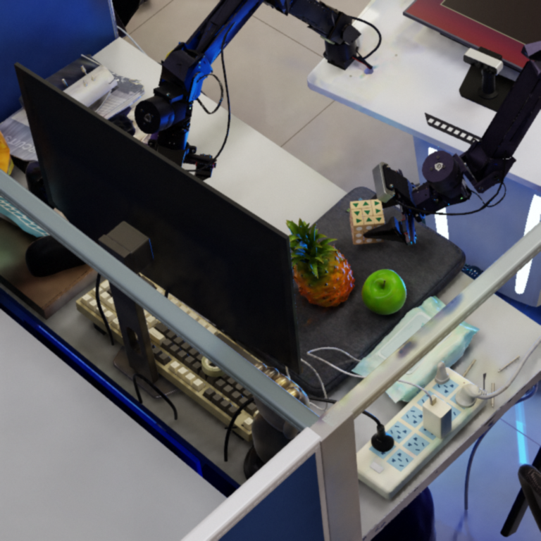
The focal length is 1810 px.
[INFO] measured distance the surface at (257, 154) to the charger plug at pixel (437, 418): 0.77 m.
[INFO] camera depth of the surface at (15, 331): 3.35 m.
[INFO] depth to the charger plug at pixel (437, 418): 3.05 m.
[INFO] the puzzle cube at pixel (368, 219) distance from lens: 3.30 m.
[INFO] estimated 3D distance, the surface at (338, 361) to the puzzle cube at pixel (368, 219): 0.27 m.
